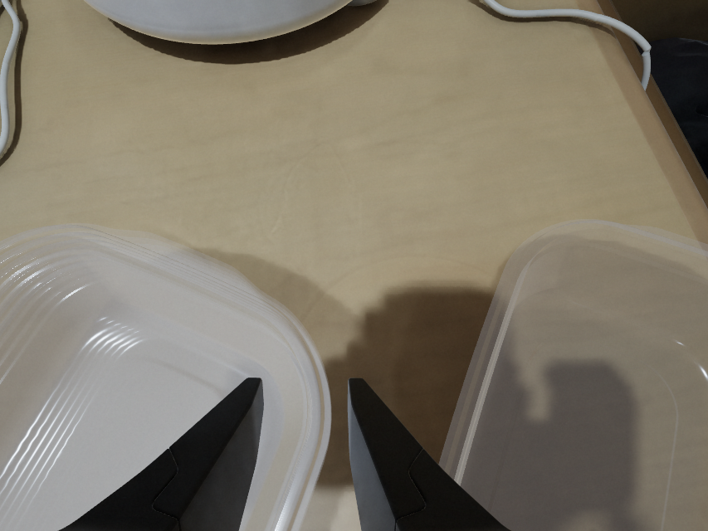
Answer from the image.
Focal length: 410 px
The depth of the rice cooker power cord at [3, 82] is 269 mm.
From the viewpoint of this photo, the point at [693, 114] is 518 mm away.
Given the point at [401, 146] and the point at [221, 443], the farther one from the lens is the point at [401, 146].
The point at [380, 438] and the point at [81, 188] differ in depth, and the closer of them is the point at [380, 438].
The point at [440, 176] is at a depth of 265 mm.
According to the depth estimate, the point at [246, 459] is 95 mm from the camera.
